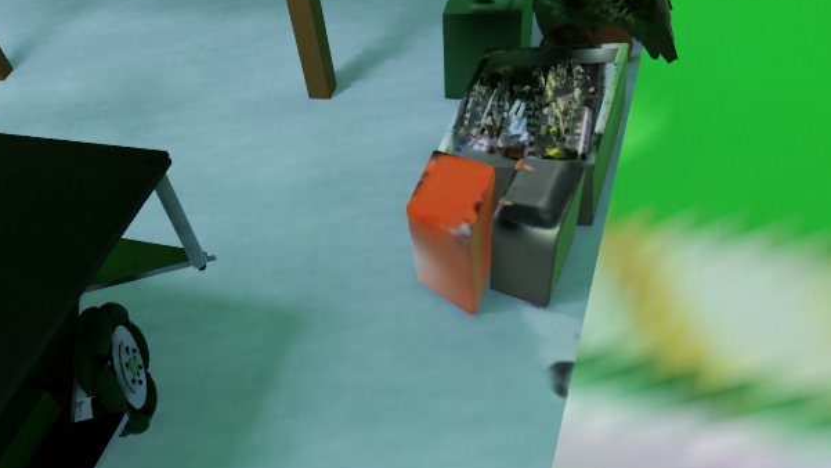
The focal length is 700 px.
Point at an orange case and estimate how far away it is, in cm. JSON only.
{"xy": [461, 213], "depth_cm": 87.3}
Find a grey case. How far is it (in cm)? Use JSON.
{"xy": [526, 208], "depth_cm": 87.6}
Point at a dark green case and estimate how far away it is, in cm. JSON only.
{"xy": [477, 3], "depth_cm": 112.6}
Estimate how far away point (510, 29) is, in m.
1.112
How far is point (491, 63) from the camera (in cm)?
113.5
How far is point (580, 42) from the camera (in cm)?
122.6
